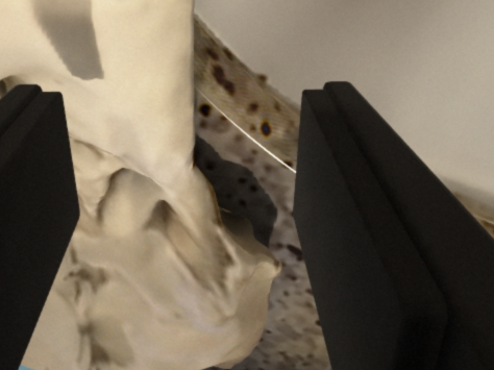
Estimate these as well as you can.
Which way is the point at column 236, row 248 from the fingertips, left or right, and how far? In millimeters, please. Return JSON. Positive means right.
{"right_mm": 11}
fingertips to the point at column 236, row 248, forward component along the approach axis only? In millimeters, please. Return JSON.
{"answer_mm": 31}
